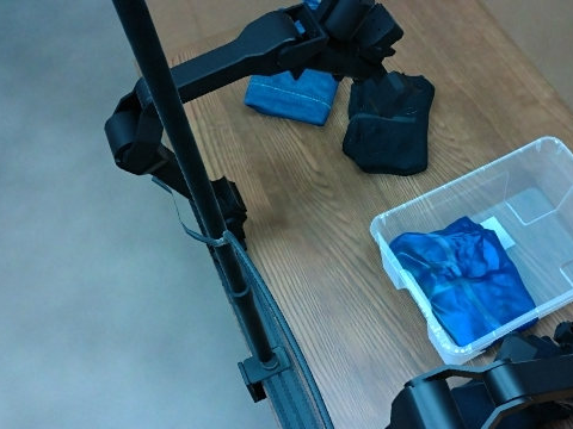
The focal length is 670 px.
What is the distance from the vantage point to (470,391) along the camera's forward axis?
41.08 inches

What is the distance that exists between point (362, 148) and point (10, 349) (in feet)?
4.39

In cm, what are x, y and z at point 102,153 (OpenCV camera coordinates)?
(-65.5, -21.9, 242.2)

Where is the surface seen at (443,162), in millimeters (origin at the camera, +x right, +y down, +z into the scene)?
(316, -105, 1336)

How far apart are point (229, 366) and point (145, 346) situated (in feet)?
0.88

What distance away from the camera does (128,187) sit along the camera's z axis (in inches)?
91.74

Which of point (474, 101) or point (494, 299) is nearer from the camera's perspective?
point (494, 299)

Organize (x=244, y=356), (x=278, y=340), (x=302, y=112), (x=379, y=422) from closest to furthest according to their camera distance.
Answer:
(x=379, y=422)
(x=278, y=340)
(x=302, y=112)
(x=244, y=356)

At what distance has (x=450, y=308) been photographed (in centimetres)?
111.9

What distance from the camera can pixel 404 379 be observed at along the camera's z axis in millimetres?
1116

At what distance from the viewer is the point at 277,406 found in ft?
3.60

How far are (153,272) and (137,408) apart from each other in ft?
1.41

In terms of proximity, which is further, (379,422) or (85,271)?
(85,271)

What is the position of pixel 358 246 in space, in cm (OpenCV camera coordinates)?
(13.6, 6.0, 125.8)

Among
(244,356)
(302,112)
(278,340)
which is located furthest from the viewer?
(244,356)

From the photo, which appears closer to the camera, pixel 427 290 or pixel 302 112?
pixel 427 290

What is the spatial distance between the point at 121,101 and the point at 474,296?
64.6 cm

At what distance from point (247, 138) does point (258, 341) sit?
53.0 cm

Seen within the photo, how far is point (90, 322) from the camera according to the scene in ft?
6.82

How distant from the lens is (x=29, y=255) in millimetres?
2228

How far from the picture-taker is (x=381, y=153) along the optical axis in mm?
1310

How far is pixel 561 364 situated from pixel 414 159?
64.2 centimetres

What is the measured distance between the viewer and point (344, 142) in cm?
137.5
